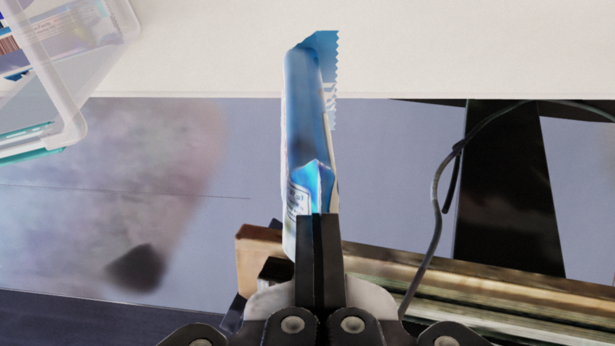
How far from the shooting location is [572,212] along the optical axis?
4.615ft

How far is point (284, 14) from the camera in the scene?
427mm

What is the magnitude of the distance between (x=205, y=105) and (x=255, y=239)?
0.877 m

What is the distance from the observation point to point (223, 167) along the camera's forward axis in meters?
1.603

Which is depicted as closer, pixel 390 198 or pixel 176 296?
pixel 390 198

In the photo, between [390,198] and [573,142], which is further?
[390,198]

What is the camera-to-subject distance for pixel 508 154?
927 mm

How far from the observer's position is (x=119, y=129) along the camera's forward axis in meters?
1.626

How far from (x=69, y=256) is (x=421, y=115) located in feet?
4.226

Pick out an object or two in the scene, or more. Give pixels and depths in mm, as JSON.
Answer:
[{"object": "wrapped bar", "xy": [298, 163], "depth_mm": 177}]

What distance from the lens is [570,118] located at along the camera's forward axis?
116.2 centimetres

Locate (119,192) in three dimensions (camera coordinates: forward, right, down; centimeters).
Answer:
(175.1, -56.3, 5.8)

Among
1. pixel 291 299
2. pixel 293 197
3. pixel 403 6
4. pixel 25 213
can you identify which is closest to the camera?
pixel 291 299

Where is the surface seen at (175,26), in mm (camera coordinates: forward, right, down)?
(454, -102, -113)

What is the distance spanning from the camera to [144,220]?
1785 millimetres

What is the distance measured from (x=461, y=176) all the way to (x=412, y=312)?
0.951 ft

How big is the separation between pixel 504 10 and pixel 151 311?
1837 millimetres

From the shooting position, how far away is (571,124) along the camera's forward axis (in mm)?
1297
